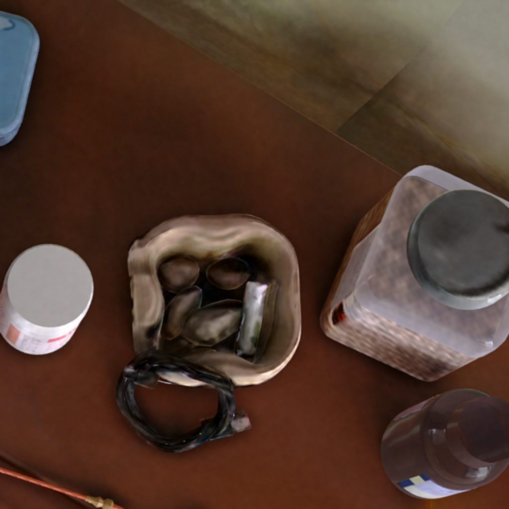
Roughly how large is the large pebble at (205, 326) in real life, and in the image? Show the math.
True span ~ 4.4 cm
Endpoints: (184, 337), (242, 308)
Span in pixels = sqrt((242 - 184)**2 + (337 - 308)**2) = 65 px
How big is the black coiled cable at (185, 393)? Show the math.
True span ~ 7.3 cm
Endpoints: (122, 415), (229, 379)
Span in pixels = sqrt((229 - 122)**2 + (415 - 379)**2) = 113 px
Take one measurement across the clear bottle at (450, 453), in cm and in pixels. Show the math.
True span ~ 6.2 cm
Endpoints: (435, 396), (461, 491)
Span in pixels = sqrt((461 - 435)**2 + (491 - 396)**2) = 98 px
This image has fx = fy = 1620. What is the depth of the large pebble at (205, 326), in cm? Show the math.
Depth = focal length * true span / span in pixels = 1620 * 4.4 / 65 = 109.7 cm
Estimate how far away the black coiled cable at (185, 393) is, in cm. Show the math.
Depth = focal length * true span / span in pixels = 1620 * 7.3 / 113 = 104.7 cm
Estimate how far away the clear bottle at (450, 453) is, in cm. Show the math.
Depth = focal length * true span / span in pixels = 1620 * 6.2 / 98 = 102.5 cm
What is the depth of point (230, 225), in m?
1.052
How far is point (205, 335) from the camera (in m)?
1.039
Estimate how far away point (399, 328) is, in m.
1.012
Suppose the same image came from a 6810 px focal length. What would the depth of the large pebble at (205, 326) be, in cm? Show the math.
Depth = focal length * true span / span in pixels = 6810 * 4.4 / 65 = 461.0 cm
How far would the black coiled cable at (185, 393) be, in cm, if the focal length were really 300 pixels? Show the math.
Depth = focal length * true span / span in pixels = 300 * 7.3 / 113 = 19.4 cm
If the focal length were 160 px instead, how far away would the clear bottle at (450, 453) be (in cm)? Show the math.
Depth = focal length * true span / span in pixels = 160 * 6.2 / 98 = 10.1 cm
